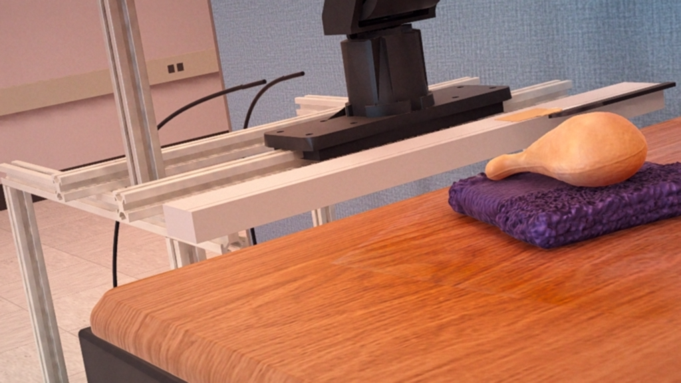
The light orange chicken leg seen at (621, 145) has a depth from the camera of 525mm.
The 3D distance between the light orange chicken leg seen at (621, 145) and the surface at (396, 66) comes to 333mm.
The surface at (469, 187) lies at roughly 586mm from the camera.
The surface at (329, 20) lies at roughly 842mm from the camera.
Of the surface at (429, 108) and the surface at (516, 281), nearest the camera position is the surface at (516, 281).
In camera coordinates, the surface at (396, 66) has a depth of 838mm.
